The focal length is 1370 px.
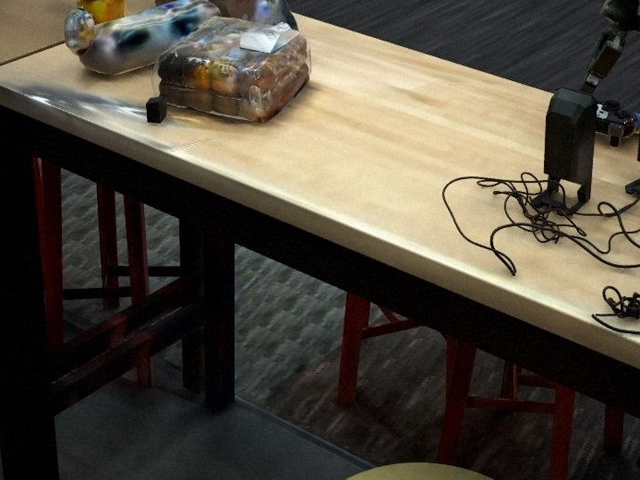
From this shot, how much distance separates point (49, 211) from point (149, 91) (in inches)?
35.52

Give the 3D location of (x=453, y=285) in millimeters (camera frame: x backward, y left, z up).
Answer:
(-1802, -177, -60)

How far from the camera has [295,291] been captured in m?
3.561

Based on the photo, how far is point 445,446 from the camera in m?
2.914

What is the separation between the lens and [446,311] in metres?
1.843

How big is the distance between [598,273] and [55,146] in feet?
3.090

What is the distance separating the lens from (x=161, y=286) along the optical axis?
11.706ft

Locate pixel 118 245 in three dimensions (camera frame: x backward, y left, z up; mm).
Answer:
(-3748, 549, -14)

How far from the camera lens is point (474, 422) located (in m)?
3.093

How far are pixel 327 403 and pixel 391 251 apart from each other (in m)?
1.345

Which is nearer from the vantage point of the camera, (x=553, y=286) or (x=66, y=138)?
(x=553, y=286)

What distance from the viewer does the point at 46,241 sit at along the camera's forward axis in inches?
122.64

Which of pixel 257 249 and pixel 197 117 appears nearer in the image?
pixel 257 249

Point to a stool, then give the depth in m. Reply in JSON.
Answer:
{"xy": [456, 415], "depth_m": 2.871}

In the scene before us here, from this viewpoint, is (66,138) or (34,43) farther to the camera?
(34,43)

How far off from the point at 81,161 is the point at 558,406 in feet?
3.567

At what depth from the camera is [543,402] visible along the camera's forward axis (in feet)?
9.329

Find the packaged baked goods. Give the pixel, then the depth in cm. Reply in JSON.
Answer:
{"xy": [271, 62], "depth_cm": 216.0}

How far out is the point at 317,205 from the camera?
1930 millimetres
